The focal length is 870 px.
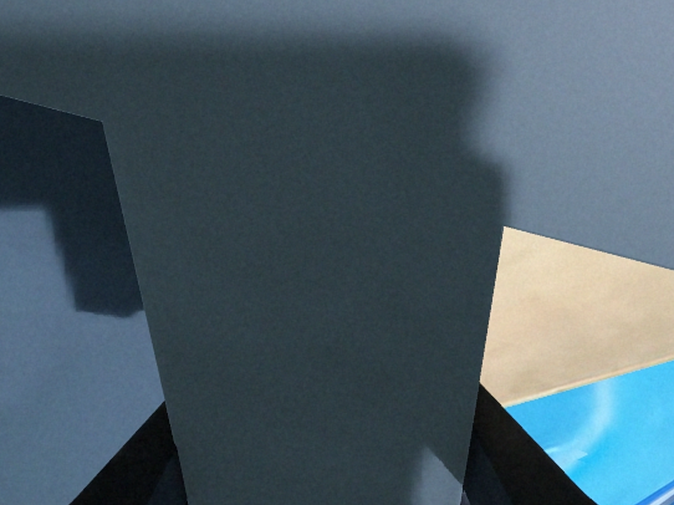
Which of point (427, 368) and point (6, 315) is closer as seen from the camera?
point (427, 368)

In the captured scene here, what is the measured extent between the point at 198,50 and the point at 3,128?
0.090 m

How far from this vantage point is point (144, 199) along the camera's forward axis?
7.2cm

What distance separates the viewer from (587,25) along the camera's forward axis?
0.061m

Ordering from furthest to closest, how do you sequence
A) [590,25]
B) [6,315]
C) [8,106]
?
[6,315] > [8,106] > [590,25]

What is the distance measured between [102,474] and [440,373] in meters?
0.036

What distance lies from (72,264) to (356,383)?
0.089 meters

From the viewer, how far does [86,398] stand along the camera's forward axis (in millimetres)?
187

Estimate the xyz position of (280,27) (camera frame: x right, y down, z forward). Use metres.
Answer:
(-0.004, -0.016, 0.061)

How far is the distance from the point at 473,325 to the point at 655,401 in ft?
1.781

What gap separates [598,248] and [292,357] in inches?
1.21

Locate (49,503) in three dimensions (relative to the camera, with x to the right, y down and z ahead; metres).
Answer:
(-0.071, 0.062, 0.214)

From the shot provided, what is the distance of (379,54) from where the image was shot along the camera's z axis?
63 mm

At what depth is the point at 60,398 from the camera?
0.612 feet

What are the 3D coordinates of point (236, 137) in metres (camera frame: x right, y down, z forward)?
(-0.008, -0.009, 0.068)

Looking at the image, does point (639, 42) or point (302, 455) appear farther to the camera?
point (302, 455)

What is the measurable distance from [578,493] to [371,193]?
0.113 ft

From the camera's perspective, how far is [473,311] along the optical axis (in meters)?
0.081

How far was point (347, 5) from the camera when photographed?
60 mm

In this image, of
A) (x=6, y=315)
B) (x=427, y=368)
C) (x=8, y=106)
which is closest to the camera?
(x=427, y=368)

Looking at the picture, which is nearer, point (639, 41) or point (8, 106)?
point (639, 41)

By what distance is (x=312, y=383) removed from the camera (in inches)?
3.45

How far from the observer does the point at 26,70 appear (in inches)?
2.50
